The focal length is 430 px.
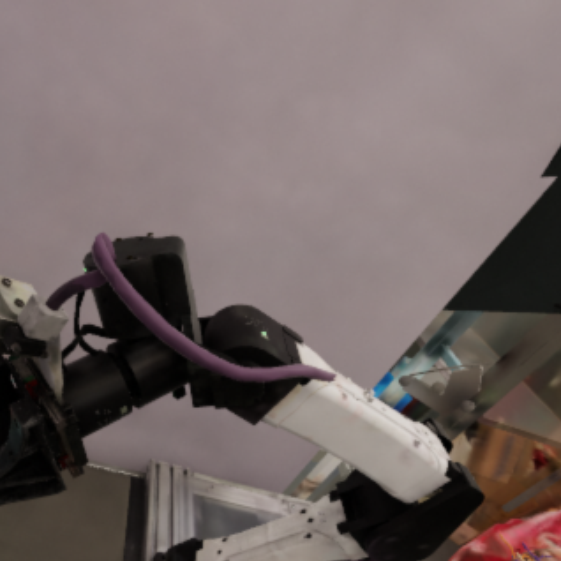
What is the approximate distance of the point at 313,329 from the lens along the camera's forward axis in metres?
0.728

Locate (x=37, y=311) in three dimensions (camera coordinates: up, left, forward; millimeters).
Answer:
(-14, 122, 204)

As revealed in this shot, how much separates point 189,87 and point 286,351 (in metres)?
0.360

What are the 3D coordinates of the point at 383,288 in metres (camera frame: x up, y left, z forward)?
(-0.034, -0.136, 0.724)

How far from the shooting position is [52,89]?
0.531 meters

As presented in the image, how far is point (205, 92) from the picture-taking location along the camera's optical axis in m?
0.574

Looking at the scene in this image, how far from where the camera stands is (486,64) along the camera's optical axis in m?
0.638

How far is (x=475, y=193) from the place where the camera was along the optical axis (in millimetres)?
696

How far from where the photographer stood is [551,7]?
0.633 m

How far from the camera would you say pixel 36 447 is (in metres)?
0.241

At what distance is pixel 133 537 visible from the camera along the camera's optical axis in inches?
23.68

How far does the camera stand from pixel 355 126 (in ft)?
2.062

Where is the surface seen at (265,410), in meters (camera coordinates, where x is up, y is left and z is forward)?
(-0.102, 0.011, 0.329)
